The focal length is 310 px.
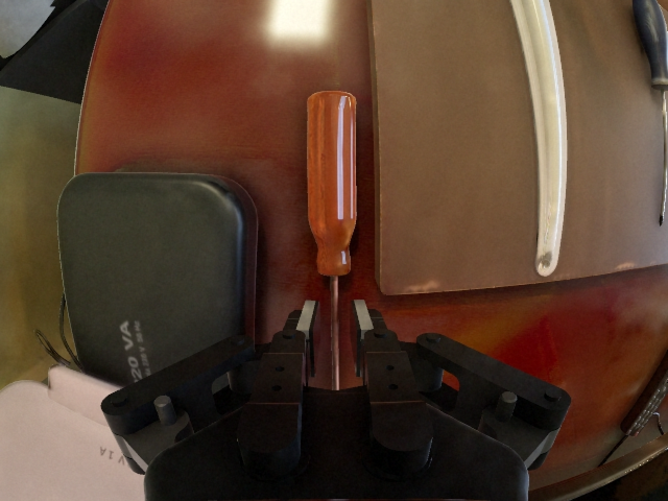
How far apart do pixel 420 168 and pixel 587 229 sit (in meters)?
0.113

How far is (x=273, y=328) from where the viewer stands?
17.6 centimetres

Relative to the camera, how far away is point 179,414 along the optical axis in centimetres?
7.3

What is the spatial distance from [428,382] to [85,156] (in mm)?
234

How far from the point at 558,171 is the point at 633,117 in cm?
9.6

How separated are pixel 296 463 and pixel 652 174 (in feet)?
0.874

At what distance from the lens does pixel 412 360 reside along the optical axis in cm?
10.1

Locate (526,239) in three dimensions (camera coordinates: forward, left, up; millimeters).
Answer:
(144, -102, 6)

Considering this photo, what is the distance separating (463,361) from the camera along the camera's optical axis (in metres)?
0.088

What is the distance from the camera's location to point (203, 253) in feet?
0.435

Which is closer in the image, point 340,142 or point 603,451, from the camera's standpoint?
point 340,142

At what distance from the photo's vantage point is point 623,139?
5.14 inches

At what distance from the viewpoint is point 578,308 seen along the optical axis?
17.4 cm

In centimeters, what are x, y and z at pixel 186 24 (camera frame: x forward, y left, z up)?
(14.0, 9.0, 13.7)

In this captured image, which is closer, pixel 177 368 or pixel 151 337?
pixel 177 368

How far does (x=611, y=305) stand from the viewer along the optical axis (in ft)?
0.572

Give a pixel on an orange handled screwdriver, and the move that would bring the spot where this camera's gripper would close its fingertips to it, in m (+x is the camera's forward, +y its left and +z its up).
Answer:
(333, 254), offset (-0.001, 0.001, 0.034)

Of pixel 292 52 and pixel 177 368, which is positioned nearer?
pixel 177 368

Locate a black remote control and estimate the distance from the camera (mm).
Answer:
(650, 396), 180 mm
